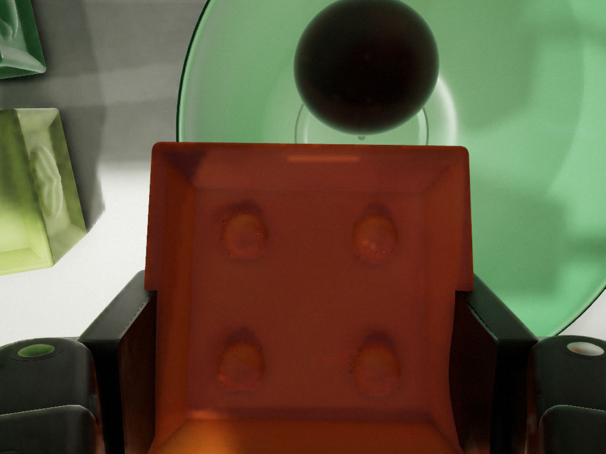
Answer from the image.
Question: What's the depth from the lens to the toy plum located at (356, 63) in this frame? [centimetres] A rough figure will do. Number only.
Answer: 20

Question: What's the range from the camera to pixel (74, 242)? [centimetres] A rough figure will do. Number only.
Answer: 23

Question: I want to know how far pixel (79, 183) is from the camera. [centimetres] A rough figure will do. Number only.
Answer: 25

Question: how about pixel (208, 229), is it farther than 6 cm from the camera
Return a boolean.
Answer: True

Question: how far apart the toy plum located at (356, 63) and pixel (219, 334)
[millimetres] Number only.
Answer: 128

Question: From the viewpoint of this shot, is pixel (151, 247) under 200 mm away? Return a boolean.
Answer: True

